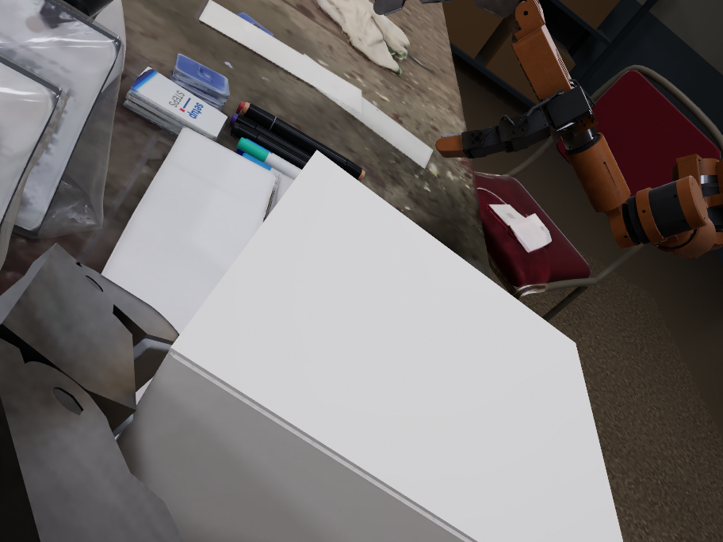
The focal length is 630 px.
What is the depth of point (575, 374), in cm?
21.4
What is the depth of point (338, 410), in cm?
12.9
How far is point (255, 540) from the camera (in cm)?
13.7
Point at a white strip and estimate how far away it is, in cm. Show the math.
Location: (304, 70)
Edge pixels: (204, 9), (361, 101)
Apparent size = √((361 − 204)² + (101 − 9)²) = 182 px
Actual size ≈ 25.1 cm
Distance = focal length × actual size / apparent size = 630 × 25.1 / 182 = 86.9 cm
